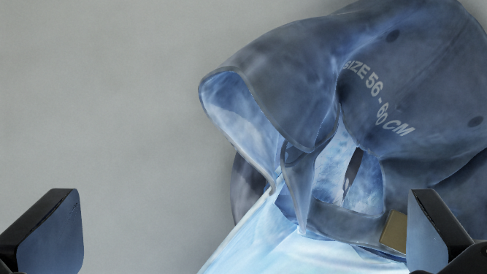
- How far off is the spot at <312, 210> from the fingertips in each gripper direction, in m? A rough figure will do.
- right 0.03 m, down 0.05 m, forward 0.12 m
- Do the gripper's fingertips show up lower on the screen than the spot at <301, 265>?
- no
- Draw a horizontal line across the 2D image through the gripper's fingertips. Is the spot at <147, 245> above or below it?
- below
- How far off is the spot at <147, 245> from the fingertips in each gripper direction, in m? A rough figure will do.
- left 0.06 m, down 0.08 m, forward 0.14 m
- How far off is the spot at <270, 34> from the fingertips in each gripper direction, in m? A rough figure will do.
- right 0.01 m, up 0.04 m, forward 0.07 m
